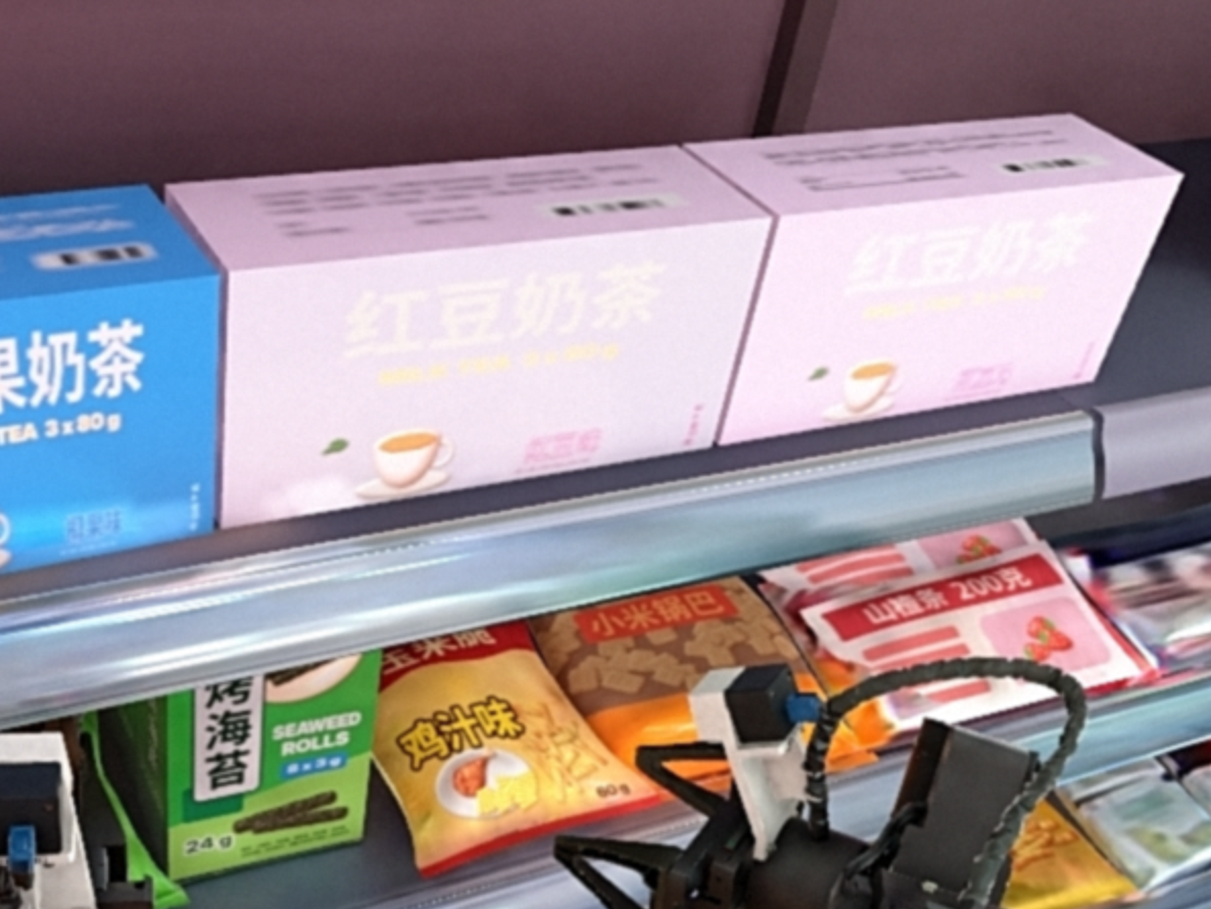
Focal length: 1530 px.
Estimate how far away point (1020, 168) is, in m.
0.86
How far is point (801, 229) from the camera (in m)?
0.78
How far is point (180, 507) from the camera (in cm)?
72.1
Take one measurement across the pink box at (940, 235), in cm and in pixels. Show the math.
Real size ≈ 16.2 cm
Edges: (929, 125), (958, 404)
Apparent size = √((958 - 929)² + (404 - 125)²) = 281 px
